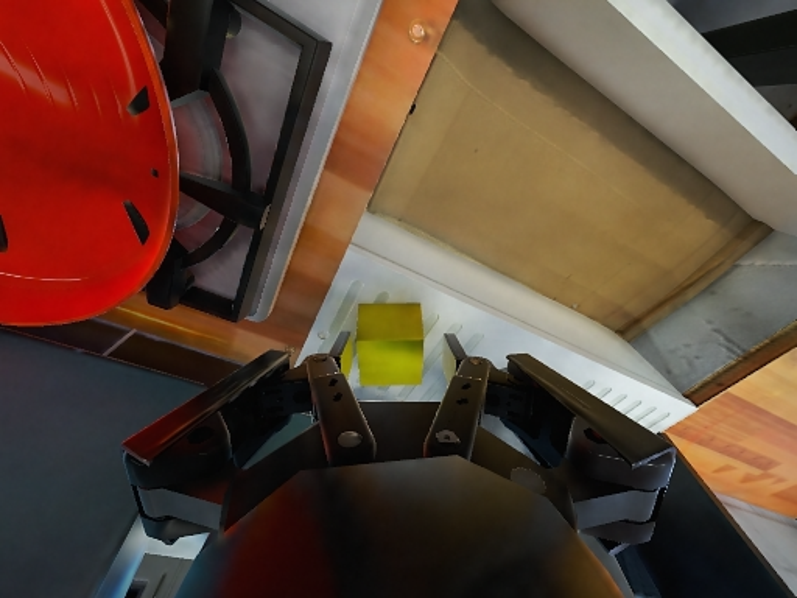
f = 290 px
Q1. The gripper must shift which way to line up with the surface at x=204, y=337, left or right?
A1. left

Q2. For the TCP to reach the surface at x=154, y=324, what translation is needed in the TCP frame? Roughly is fine.
A2. left 16cm, up 1cm and forward 2cm

Q3. What's the left-right and up-down distance between where the gripper is pointing and the surface at x=545, y=105? Roughly is fine.
A3. right 10cm and up 15cm

Q4. Compute the distance along the gripper's forward axis from the finger tips to the surface at x=204, y=337. Roughly is fine.
A4. around 2cm

Q5. If we only count the gripper's forward direction, how far is the surface at x=545, y=105 from the fingertips? Roughly is fine.
A5. around 6cm

